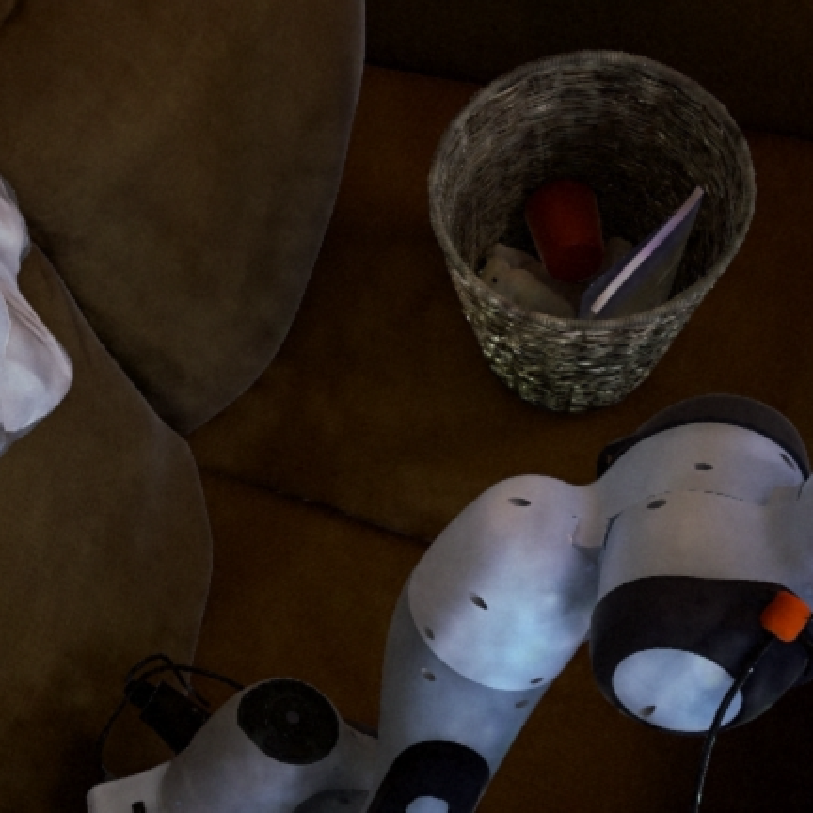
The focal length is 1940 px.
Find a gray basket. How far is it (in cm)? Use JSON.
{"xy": [475, 187], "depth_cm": 182.3}
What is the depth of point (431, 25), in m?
2.063
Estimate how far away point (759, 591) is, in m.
1.031
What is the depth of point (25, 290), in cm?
160.1
